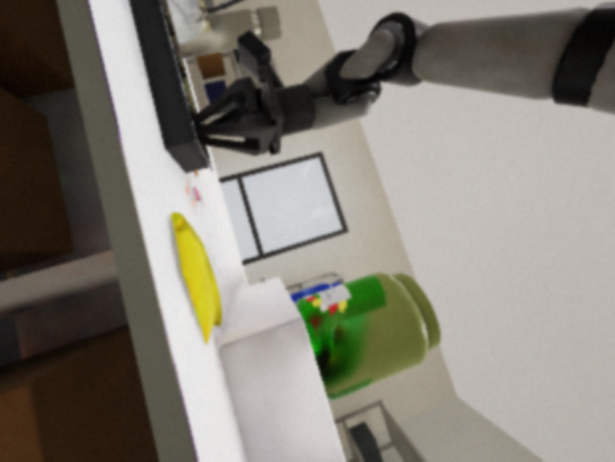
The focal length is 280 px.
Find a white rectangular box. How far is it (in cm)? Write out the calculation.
Position in the image: (257, 375)
Edges: (228, 392), (316, 365)
Size in pixels = √((316 - 228)² + (392 - 365)²) = 92 px
Real size ≈ 8.4 cm
Distance from the camera = focal length × real size / size in pixels = 280 × 8.4 / 92 = 25.6 cm
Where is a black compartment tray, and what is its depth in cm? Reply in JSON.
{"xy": [152, 19], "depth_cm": 31.4}
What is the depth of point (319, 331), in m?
0.303
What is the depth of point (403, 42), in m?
0.272
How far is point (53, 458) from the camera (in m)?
0.336
